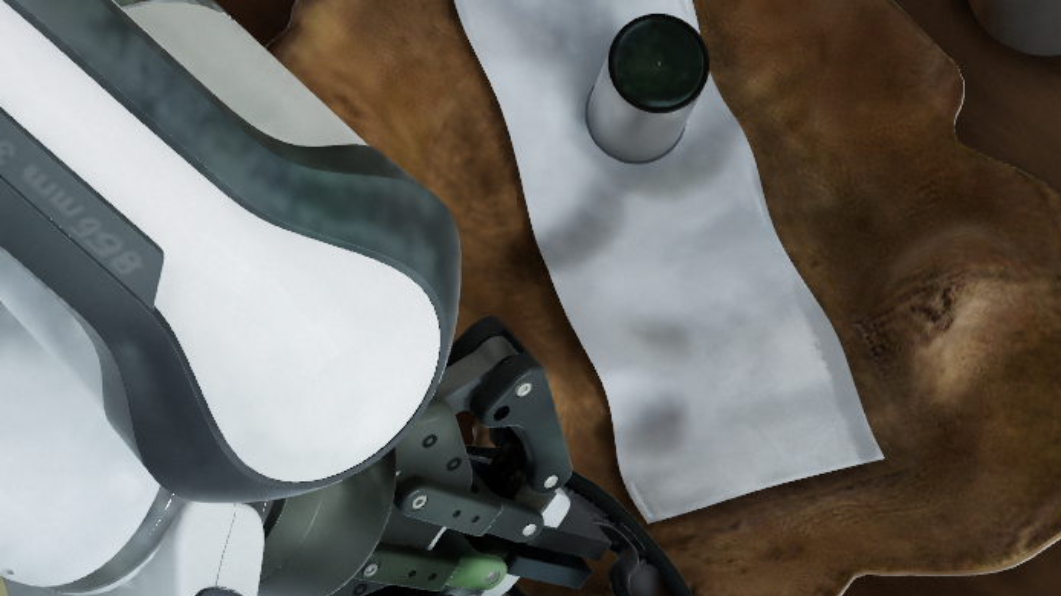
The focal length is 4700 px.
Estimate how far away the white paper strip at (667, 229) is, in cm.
161.4
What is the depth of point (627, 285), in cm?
158.2
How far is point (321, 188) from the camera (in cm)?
114.7
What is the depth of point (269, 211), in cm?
113.4
